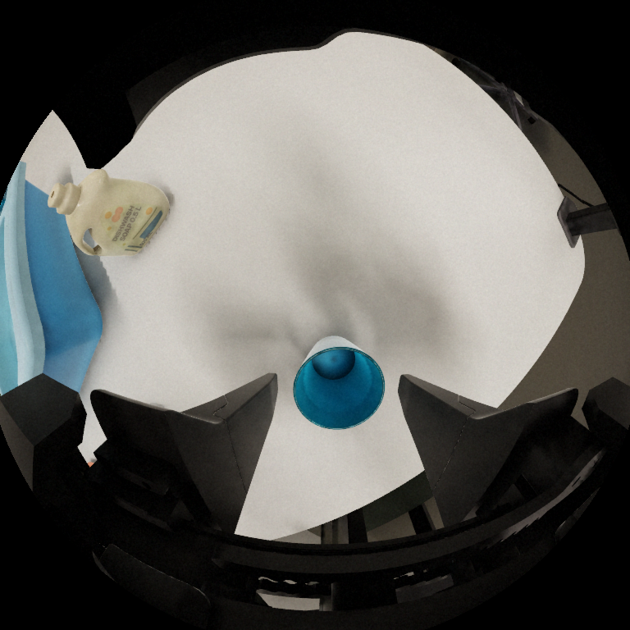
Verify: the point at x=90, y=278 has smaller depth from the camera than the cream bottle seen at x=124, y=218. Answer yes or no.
No

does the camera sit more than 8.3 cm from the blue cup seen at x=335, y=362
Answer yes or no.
Yes

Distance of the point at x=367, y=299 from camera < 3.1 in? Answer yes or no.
No

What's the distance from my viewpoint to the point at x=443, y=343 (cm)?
14.7 cm

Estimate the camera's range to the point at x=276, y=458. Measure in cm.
16.0 cm

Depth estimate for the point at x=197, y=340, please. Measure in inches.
5.9 in

